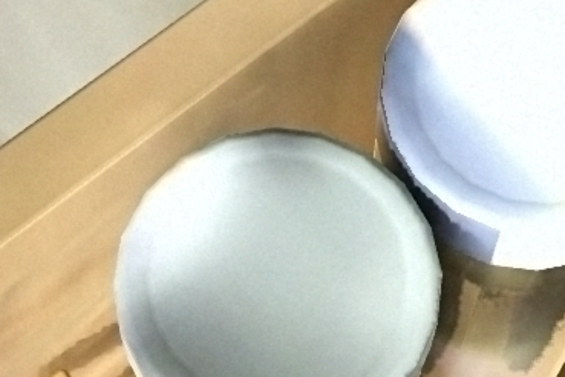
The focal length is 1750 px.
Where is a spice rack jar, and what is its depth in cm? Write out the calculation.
Location: (236, 275)
Opposite edges: (117, 318), (437, 318)
Span in the image = 437 - 117 = 320 px
True span: about 3.9 cm
Distance from the camera = focal length * true span / span in the image = 1750 * 3.9 / 320 = 21.3 cm
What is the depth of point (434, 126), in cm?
22.4
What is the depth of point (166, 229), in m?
0.218
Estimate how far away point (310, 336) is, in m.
0.213
